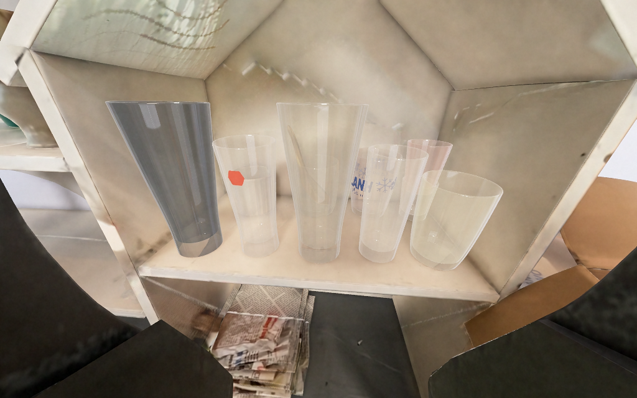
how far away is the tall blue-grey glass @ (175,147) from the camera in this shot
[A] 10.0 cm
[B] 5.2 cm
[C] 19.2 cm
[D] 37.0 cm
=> [C] 19.2 cm
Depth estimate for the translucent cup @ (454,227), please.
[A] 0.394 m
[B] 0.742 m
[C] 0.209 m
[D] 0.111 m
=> [C] 0.209 m
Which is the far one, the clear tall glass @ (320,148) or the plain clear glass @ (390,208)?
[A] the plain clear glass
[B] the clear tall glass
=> [A] the plain clear glass
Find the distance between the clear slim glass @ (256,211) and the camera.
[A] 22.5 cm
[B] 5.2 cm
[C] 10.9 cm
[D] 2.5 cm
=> [A] 22.5 cm
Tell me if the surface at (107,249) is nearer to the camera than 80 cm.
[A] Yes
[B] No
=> [A] Yes
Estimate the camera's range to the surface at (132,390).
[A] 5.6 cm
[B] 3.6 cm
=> [B] 3.6 cm
